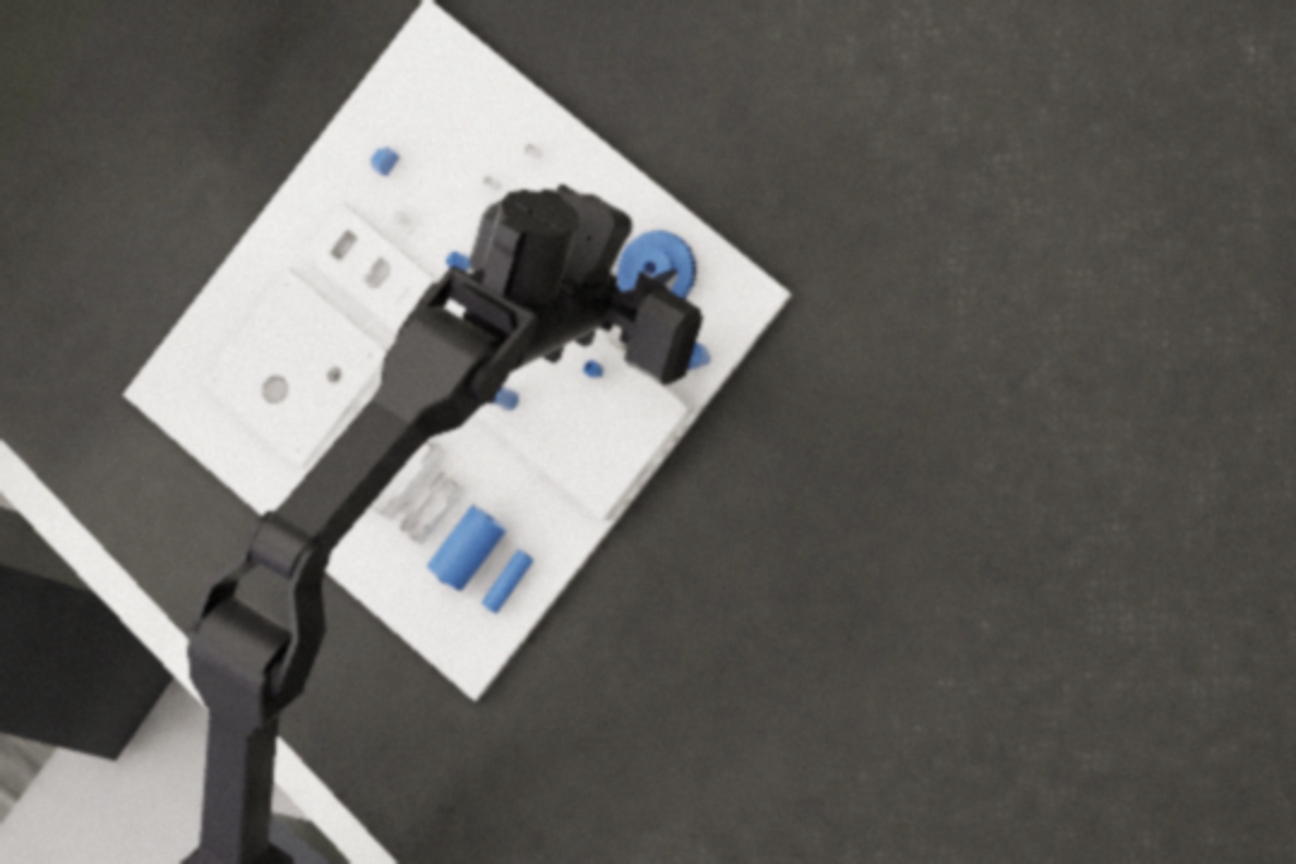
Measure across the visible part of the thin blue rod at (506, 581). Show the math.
Real size ≈ 5.0 cm
Edge pixels: (488, 609), (526, 554)
Apparent size = √((526 − 488)² + (609 − 554)²) = 67 px
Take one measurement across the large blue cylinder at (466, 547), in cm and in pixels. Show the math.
Real size ≈ 6.1 cm
Edge pixels: (441, 581), (491, 516)
Apparent size = √((491 − 441)² + (581 − 516)²) = 82 px
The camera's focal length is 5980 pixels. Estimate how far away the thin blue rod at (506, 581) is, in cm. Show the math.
Depth = focal length × real size ÷ apparent size = 5980 × 5.0 ÷ 67 = 446.3 cm
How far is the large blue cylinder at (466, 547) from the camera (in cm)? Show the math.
Depth = focal length × real size ÷ apparent size = 5980 × 6.1 ÷ 82 = 444.9 cm
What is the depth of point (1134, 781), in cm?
427.6
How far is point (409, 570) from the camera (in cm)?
448.2
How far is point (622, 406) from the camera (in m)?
4.431
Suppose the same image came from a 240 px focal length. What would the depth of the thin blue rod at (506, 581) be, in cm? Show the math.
Depth = focal length × real size ÷ apparent size = 240 × 5.0 ÷ 67 = 17.9 cm
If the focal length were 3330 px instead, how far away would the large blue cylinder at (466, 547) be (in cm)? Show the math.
Depth = focal length × real size ÷ apparent size = 3330 × 6.1 ÷ 82 = 247.7 cm
